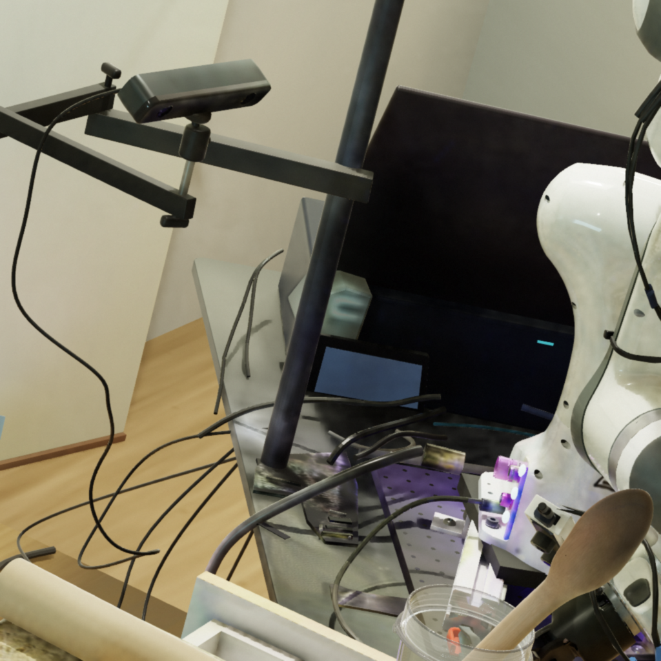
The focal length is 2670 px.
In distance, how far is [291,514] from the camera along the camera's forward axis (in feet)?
8.893

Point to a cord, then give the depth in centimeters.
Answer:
(429, 413), 279.6 centimeters

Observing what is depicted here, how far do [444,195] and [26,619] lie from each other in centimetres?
90.7

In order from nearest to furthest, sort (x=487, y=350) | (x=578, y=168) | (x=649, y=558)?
(x=649, y=558), (x=578, y=168), (x=487, y=350)

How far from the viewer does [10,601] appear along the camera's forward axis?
2.090 meters

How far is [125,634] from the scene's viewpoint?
2053 millimetres

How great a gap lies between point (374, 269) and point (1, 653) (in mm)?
1024

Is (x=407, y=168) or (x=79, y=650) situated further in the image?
(x=407, y=168)

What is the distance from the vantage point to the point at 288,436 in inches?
109.56

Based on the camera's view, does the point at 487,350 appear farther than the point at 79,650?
Yes

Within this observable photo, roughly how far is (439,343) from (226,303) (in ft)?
1.026

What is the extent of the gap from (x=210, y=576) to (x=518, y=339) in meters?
0.754

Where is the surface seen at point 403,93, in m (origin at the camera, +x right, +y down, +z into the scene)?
(0.072, -0.236, 2.668)

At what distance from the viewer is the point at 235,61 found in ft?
7.715

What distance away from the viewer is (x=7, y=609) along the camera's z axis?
209.4 centimetres

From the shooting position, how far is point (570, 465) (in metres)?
2.549

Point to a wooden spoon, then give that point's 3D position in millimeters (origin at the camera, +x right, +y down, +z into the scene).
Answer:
[629, 518], at (205, 129, 1833)

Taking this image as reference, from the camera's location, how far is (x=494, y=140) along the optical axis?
2726 mm

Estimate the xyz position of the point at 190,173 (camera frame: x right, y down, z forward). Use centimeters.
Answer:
(-12.3, -13.7, 233.3)
